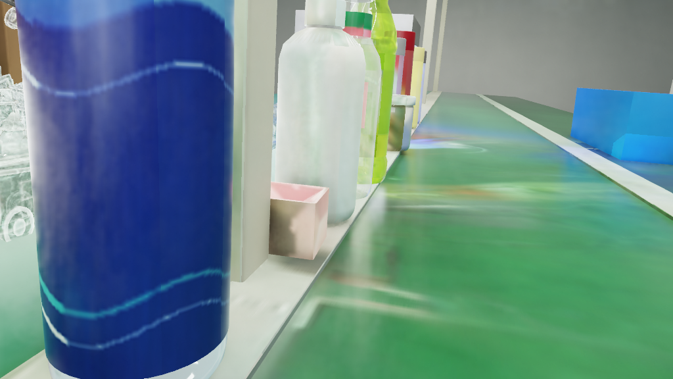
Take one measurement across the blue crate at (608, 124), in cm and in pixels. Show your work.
Real span ~ 12.5 cm
Opposite edges: (620, 159), (625, 90)
Apparent span = sqrt((625 - 620)**2 + (159 - 90)**2) = 69 px
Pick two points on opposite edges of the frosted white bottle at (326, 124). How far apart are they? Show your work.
Real span ~ 6.6 cm
Opposite edges: (276, 120), (361, 127)
Apparent span = sqrt((361 - 276)**2 + (127 - 120)**2) = 85 px
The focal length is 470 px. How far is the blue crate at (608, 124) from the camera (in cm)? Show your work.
Distance = focal length * real span / apparent span = 470 * 12.5 / 69 = 85.1 cm
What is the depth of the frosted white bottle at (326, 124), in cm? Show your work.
Distance = focal length * real span / apparent span = 470 * 6.6 / 85 = 36.5 cm
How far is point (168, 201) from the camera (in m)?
0.145
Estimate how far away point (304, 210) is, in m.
0.297
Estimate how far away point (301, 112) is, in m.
0.348
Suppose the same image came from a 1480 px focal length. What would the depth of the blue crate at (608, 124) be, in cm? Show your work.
Distance = focal length * real span / apparent span = 1480 * 12.5 / 69 = 268.1 cm
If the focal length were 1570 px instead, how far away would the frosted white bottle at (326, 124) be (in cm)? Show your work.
Distance = focal length * real span / apparent span = 1570 * 6.6 / 85 = 121.9 cm
